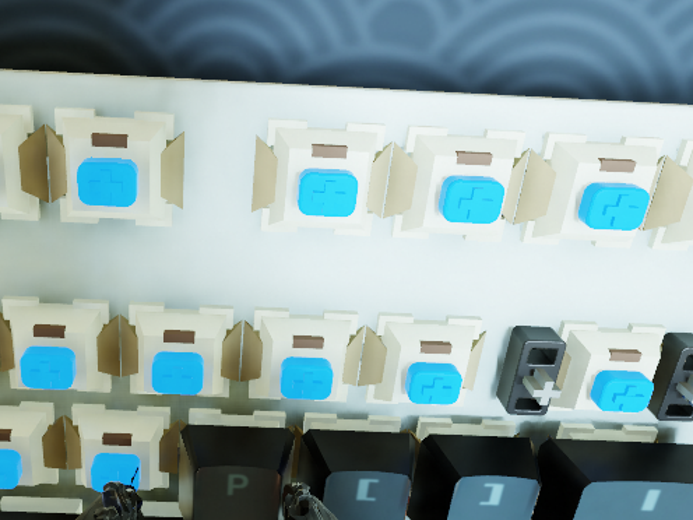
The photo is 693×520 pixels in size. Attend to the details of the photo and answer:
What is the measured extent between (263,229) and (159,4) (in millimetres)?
51

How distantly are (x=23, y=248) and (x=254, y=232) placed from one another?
1.34 inches

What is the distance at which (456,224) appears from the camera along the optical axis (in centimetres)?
9.8

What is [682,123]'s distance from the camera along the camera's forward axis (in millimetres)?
104

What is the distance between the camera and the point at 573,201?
100 mm

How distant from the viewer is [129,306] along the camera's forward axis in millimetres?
100

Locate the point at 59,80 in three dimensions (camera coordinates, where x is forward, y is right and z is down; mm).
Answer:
(88, -38, -24)

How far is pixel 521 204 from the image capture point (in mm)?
104

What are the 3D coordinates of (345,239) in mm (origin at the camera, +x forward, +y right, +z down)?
(103, -1, -3)

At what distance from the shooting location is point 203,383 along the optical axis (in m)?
0.10

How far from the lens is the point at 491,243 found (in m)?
0.11

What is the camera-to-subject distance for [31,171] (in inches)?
3.53

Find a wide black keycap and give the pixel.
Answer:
(576, 503)

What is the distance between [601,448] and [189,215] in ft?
0.24

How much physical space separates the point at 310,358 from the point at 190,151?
3.4cm
